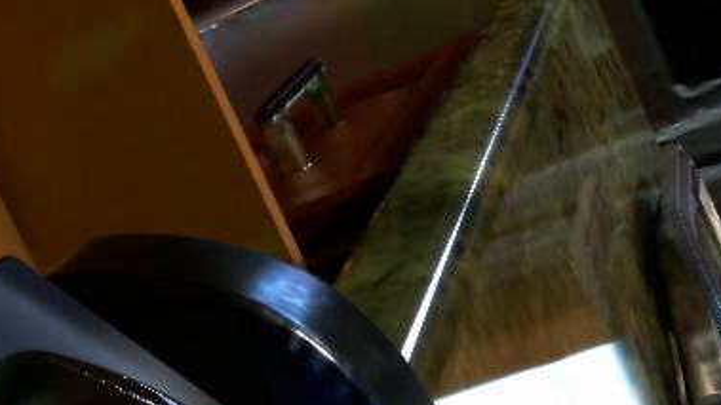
How far is pixel column 130, row 345 from where the picture was taken?
Pixel column 130, row 345 sits about 25.4 cm away.

How far is pixel column 514, row 356 from where the picture was taken?
Pixel column 514, row 356 sits about 37.0 cm away.

How far is pixel column 440, row 210 from where the picture was taken?
Pixel column 440, row 210 sits about 39.0 cm away.

How far is pixel column 545, row 18 from where the picture was taken?
Pixel column 545, row 18 sits about 64.1 cm away.

How far is pixel column 324, row 293 from where the picture was taken?
Pixel column 324, row 293 sits about 26.7 cm away.

